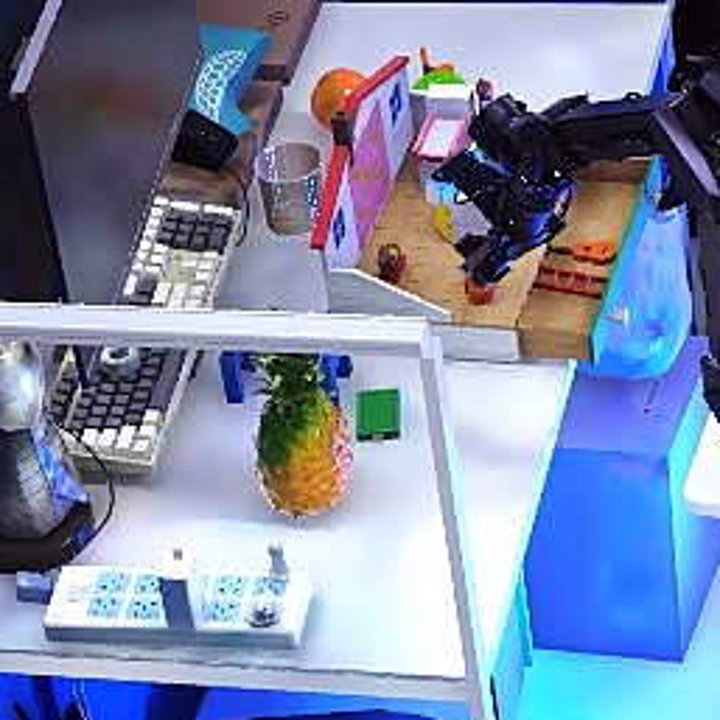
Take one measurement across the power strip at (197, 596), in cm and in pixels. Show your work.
Real span ≈ 26.4 cm
Edge pixels: (53, 596), (310, 596)
Apparent span = 310 - 53 = 257 px
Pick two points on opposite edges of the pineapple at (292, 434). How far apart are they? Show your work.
Real span ≈ 9.7 cm
Edge pixels: (252, 438), (347, 430)
Apparent span = √((347 - 252)² + (438 - 430)²) = 95 px
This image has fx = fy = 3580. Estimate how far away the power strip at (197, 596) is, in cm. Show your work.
Distance = focal length · real span / apparent span = 3580 · 26.4 / 257 = 367.8 cm
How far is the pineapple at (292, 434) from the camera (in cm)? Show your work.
Distance = focal length · real span / apparent span = 3580 · 9.7 / 95 = 365.5 cm
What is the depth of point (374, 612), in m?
3.60
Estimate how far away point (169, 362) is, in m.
3.88
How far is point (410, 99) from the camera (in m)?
4.09
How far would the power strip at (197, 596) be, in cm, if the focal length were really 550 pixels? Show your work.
Distance = focal length · real span / apparent span = 550 · 26.4 / 257 = 56.5 cm
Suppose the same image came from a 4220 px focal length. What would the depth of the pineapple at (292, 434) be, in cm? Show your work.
Distance = focal length · real span / apparent span = 4220 · 9.7 / 95 = 430.9 cm
